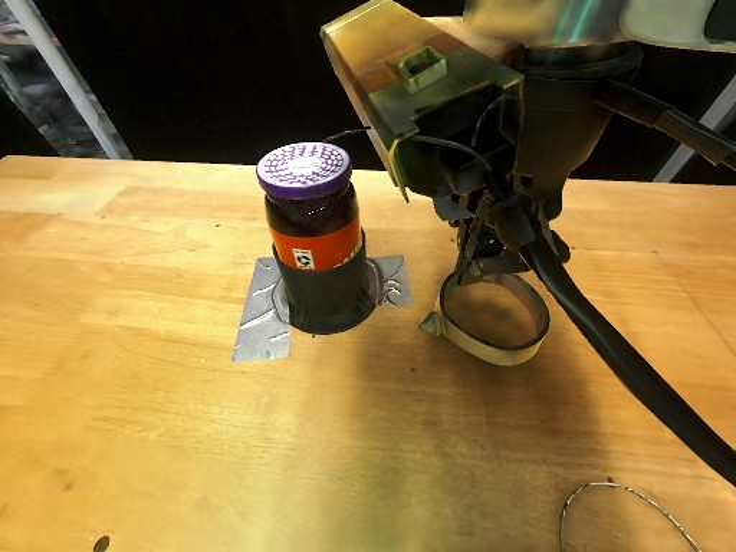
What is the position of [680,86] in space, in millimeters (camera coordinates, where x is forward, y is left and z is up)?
(532, -565, 342)

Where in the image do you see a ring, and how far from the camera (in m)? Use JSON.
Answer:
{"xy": [490, 352], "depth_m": 0.213}

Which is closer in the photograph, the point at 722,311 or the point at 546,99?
the point at 546,99

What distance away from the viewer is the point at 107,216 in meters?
0.390

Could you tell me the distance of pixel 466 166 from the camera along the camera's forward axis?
0.071m

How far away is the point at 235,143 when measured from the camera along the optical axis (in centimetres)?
73.9

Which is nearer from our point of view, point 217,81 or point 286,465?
point 286,465

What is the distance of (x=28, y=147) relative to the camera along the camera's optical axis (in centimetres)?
60.5

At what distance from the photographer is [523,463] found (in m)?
0.200

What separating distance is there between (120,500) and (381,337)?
0.210 metres

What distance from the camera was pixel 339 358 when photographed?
253 mm

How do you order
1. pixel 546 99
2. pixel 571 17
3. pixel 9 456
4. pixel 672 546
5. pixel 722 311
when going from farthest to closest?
pixel 722 311 → pixel 9 456 → pixel 672 546 → pixel 546 99 → pixel 571 17

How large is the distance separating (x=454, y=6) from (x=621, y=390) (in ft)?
2.041

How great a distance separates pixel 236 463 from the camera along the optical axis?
20.4 centimetres

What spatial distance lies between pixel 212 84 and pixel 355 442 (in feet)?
2.476

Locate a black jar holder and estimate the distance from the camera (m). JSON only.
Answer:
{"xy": [273, 309], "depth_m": 0.285}

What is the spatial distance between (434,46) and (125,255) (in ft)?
1.290

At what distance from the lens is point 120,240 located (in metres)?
0.358

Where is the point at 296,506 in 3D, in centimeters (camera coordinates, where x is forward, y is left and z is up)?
(18.8, 4.5, -14.7)
